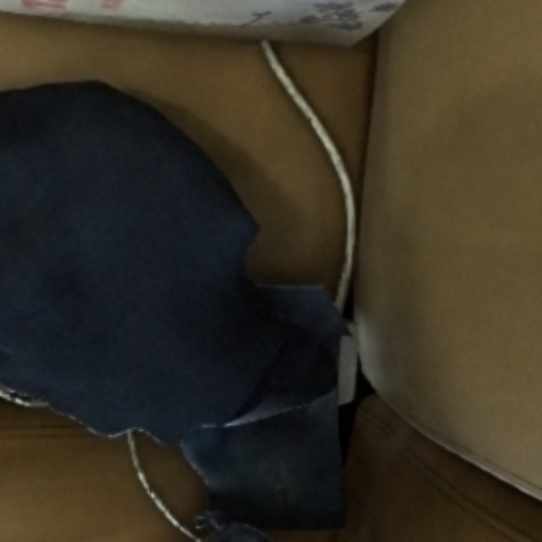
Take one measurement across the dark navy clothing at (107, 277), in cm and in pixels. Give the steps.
Physical size ≈ 22.5 cm
Opposite edges: (50, 406), (174, 126)
Size in pixels = √((174 - 50)² + (406 - 126)²) = 306 px
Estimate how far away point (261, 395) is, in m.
0.51
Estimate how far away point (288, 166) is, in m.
0.55
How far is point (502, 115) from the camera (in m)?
0.38
